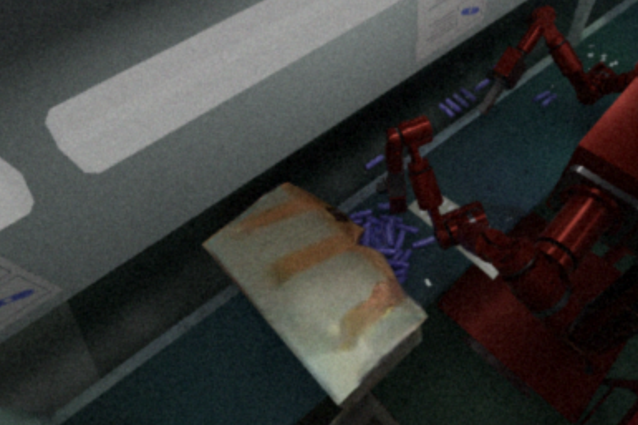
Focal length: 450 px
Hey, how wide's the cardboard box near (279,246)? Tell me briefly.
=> That'd be about 272mm.
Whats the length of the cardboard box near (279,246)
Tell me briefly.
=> 524mm or so.
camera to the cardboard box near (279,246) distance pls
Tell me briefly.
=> Roughly 1049mm from the viewpoint.
